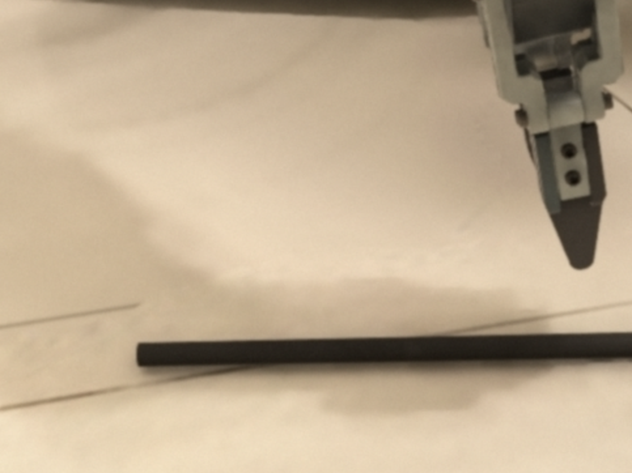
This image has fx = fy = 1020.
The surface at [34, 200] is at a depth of 568mm.
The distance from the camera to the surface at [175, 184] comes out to 572mm.
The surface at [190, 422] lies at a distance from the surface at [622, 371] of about 167mm.
